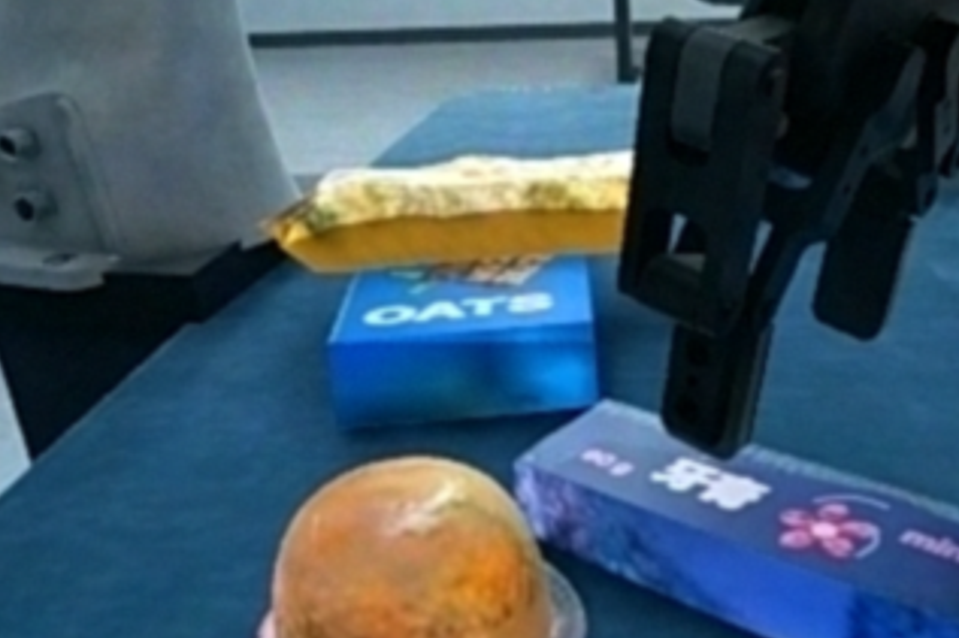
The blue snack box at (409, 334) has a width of 97 millimeters.
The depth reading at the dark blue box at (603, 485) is 338 millimeters.
